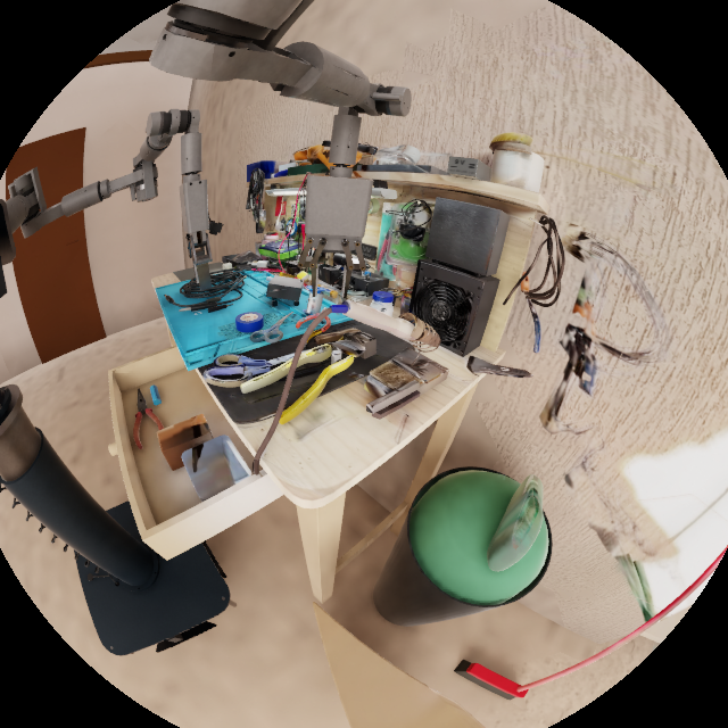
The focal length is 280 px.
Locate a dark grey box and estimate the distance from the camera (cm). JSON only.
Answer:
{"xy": [479, 241], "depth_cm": 42.2}

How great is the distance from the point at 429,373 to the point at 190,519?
0.373 metres

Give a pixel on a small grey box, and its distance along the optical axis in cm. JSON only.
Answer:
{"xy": [480, 168], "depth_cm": 35.3}

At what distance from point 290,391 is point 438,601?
0.458 m

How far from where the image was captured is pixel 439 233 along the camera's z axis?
46.5 cm

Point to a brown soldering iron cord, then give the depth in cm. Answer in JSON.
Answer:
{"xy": [304, 337], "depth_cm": 26.7}

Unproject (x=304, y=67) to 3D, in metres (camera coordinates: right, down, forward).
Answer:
(-0.046, -0.228, 0.126)

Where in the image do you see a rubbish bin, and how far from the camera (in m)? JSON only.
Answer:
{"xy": [495, 554], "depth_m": 0.318}

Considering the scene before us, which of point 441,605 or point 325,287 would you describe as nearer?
point 441,605

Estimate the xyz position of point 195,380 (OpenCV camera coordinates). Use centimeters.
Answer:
(-33.1, 3.2, 48.2)

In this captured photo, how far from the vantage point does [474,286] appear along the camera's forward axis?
44.7cm

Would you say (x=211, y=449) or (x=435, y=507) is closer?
(x=211, y=449)

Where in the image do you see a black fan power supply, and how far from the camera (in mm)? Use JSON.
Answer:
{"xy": [445, 287], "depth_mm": 489}

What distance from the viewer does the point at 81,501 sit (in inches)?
13.01

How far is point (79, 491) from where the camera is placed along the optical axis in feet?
1.098

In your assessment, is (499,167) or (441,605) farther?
(441,605)

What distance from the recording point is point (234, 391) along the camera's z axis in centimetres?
35.2

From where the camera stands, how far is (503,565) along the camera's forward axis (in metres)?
0.313

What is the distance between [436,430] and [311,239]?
547mm

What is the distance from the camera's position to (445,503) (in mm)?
453

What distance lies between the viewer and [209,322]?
1.661 feet

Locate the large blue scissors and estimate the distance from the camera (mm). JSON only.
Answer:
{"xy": [246, 364], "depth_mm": 391}

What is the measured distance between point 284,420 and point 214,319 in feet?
1.109
